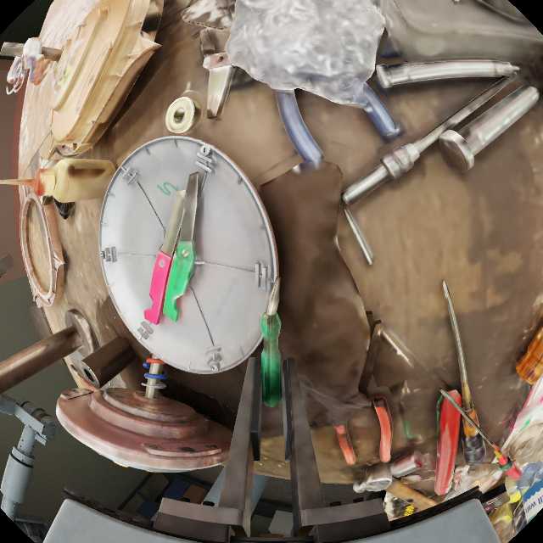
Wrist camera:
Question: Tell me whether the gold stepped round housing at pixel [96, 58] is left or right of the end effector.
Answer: Left.

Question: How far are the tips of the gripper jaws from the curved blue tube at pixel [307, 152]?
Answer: 13.9 centimetres.

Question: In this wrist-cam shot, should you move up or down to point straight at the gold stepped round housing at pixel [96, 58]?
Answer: Up.

